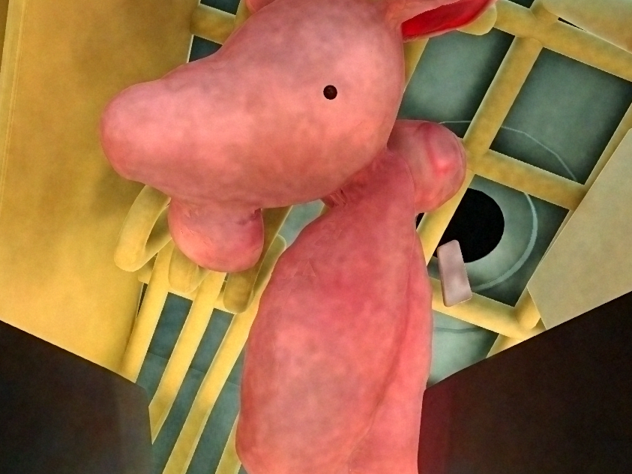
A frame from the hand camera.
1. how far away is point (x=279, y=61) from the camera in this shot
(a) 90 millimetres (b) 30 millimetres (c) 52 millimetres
a
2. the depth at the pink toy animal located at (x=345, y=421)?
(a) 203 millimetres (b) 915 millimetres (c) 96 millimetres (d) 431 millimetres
c
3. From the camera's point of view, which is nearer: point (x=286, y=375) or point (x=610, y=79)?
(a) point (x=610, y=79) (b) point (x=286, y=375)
b
